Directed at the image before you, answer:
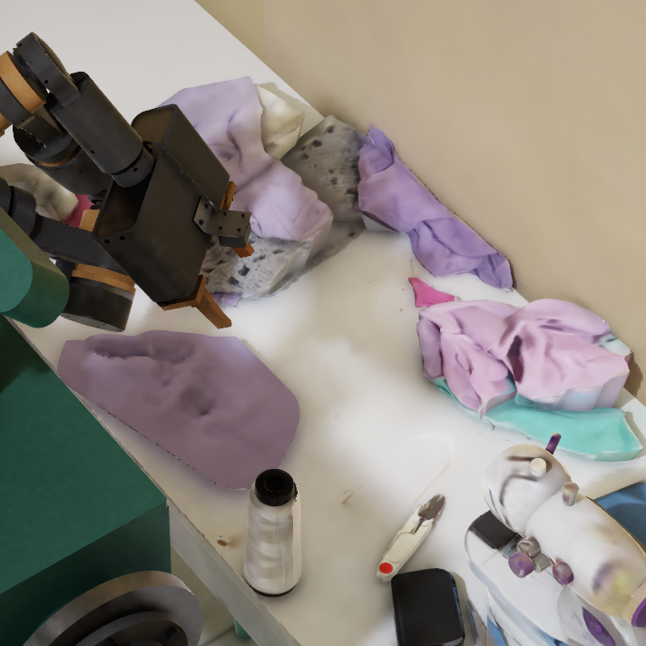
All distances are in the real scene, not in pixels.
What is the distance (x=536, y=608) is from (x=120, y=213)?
1.636ft

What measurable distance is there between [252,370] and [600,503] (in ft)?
1.19

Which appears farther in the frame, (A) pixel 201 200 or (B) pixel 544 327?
(B) pixel 544 327

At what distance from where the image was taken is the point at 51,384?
157.6 cm

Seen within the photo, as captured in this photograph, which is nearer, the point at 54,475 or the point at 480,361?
the point at 54,475

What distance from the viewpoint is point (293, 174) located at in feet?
7.43

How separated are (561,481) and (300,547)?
0.869 ft

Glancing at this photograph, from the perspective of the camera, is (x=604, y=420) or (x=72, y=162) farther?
(x=604, y=420)

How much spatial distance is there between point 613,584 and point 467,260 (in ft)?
1.90

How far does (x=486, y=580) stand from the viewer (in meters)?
1.91

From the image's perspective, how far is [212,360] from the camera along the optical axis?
215.0cm

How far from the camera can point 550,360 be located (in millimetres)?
2109

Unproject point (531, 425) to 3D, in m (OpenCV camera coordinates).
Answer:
(0.202, 0.100, 2.111)

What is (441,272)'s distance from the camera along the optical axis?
2261 mm

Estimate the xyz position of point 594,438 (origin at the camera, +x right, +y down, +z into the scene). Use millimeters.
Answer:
(261, 111, 2093)

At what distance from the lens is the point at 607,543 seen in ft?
5.84

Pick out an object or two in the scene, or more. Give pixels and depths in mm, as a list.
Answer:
- mint green cloth [577, 432]: 2102 mm
- white mini sewing machine [609, 625]: 1828 mm
- thread cone [269, 499]: 1883 mm
- purple cloth [463, 251]: 2273 mm
- light pink bundled cloth [543, 340]: 2121 mm
- black foot pedal [432, 632]: 1926 mm

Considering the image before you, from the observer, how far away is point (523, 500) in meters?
1.81
